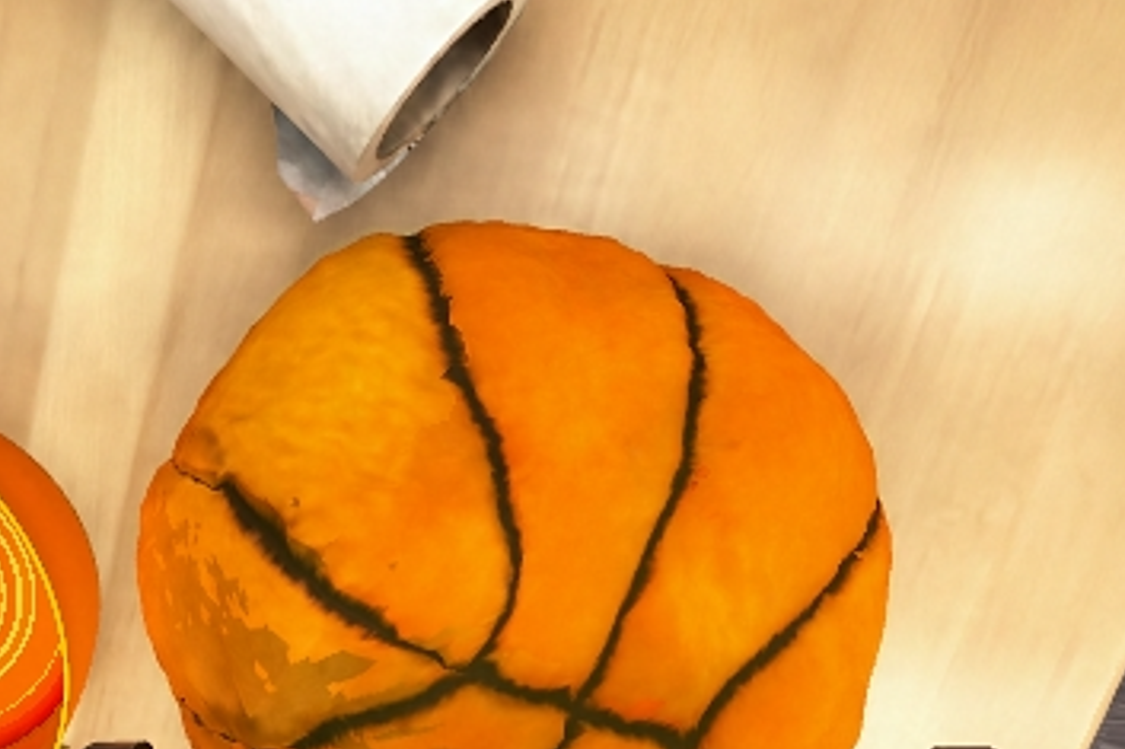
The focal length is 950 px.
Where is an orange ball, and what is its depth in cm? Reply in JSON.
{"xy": [616, 683], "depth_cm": 13.9}
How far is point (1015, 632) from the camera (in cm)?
24.6
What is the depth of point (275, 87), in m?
0.182
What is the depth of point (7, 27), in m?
0.216
